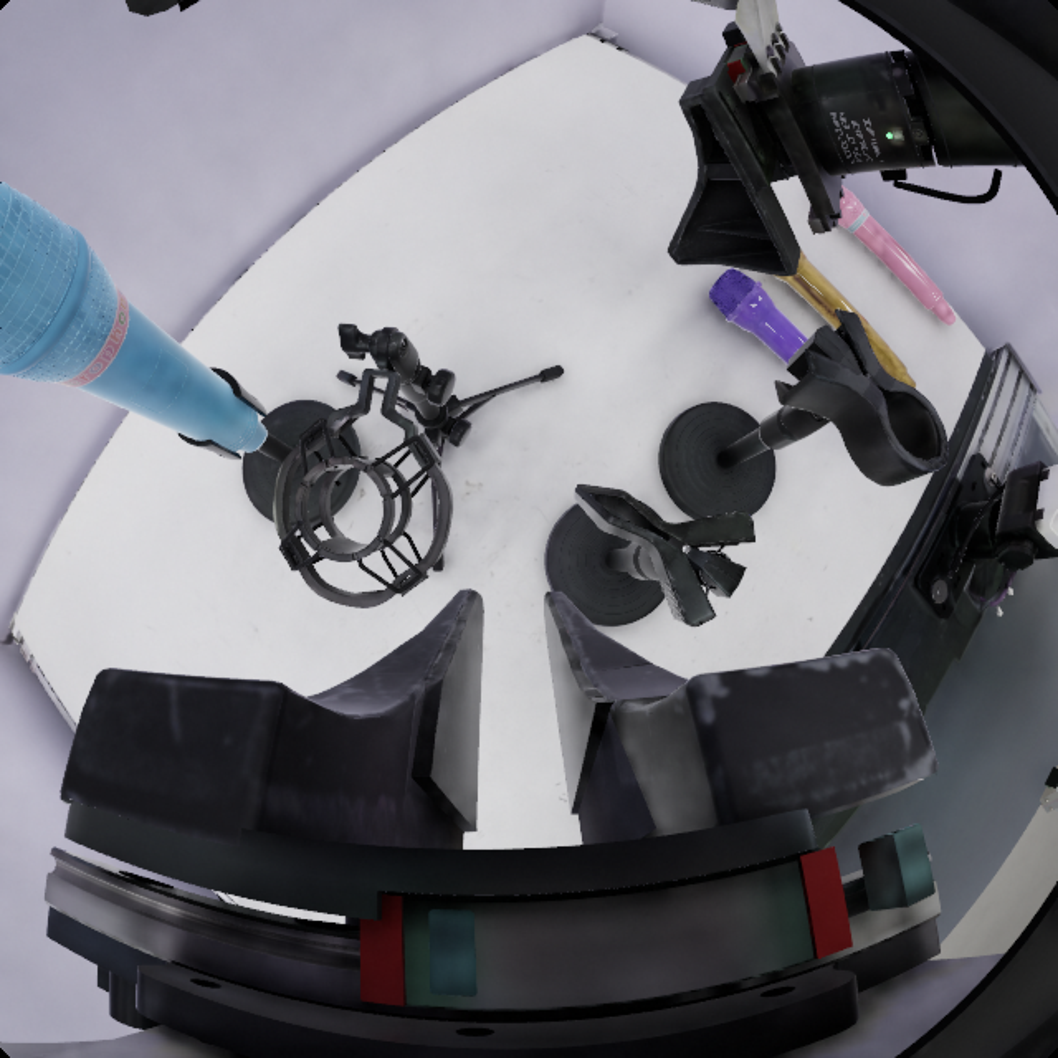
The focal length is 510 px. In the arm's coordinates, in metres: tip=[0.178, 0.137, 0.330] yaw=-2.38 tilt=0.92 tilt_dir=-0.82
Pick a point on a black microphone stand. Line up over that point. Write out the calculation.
Black microphone stand: pixel (435, 392)
Where the gripper would land: (517, 573)
Offset right in the picture ≈ -0.039 m
Offset up in the picture ≈ 0.104 m
Picture right, in the arm's axes = (cos(yaw), sin(yaw)) = (cos(-2.38), sin(-2.38)) = (-0.724, -0.690)
Picture up, in the arm's axes = (-sin(yaw), cos(yaw)) = (0.690, -0.724)
Move = offset right * picture right + offset up * picture up = -0.039 * (-0.724, -0.690) + 0.104 * (0.690, -0.724) = (0.100, -0.048) m
New position = tip + move = (0.178, 0.137) + (0.100, -0.048) = (0.278, 0.089) m
Distance to move = sqrt(0.100^2 + (-0.048)^2) = 0.111 m
Already lined up (within 0.02 m)? 0.111 >= 0.02, so no
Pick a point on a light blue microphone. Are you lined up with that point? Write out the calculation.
Light blue microphone: pixel (45, 298)
Where the gripper would land: (517, 573)
Offset right in the picture ≈ -0.109 m
Offset up in the picture ≈ 0.075 m
Picture right, in the arm's axes = (cos(yaw), sin(yaw)) = (cos(-2.38), sin(-2.38)) = (-0.724, -0.690)
Picture up, in the arm's axes = (-sin(yaw), cos(yaw)) = (0.690, -0.724)
Move = offset right * picture right + offset up * picture up = -0.109 * (-0.724, -0.690) + 0.075 * (0.690, -0.724) = (0.131, 0.021) m
New position = tip + move = (0.178, 0.137) + (0.131, 0.021) = (0.309, 0.158) m
Distance to move = sqrt(0.131^2 + 0.021^2) = 0.133 m
Lined up (within 0.02 m)? 0.133 >= 0.02, so no
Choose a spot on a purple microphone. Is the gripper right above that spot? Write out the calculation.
Purple microphone: pixel (756, 308)
Where the gripper would land: (517, 573)
Offset right in the picture ≈ 0.227 m
Offset up in the picture ≈ 0.221 m
Picture right, in the arm's axes = (cos(yaw), sin(yaw)) = (cos(-2.38), sin(-2.38)) = (-0.724, -0.690)
Picture up, in the arm's axes = (-sin(yaw), cos(yaw)) = (0.690, -0.724)
Move = offset right * picture right + offset up * picture up = 0.227 * (-0.724, -0.690) + 0.221 * (0.690, -0.724) = (-0.012, -0.317) m
New position = tip + move = (0.178, 0.137) + (-0.012, -0.317) = (0.166, -0.180) m
Distance to move = sqrt((-0.012)^2 + (-0.317)^2) = 0.317 m
Lined up (within 0.02 m)? 0.317 >= 0.02, so no
